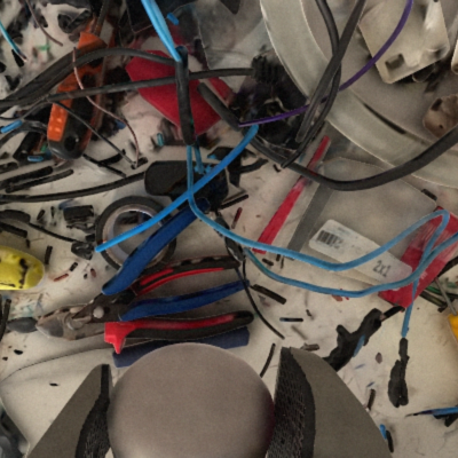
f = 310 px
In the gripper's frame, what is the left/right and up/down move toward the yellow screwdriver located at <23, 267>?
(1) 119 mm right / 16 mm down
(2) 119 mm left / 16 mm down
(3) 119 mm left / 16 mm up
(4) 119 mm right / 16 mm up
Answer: (2) 119 mm left / 16 mm down
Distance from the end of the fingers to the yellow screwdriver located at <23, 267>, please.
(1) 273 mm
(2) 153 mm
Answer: (2) 153 mm
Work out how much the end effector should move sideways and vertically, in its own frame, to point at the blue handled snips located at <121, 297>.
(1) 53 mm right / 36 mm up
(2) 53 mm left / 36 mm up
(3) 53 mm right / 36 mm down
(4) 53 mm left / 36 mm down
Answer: (4) 53 mm left / 36 mm down
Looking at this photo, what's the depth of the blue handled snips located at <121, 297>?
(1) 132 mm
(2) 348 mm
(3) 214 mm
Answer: (3) 214 mm
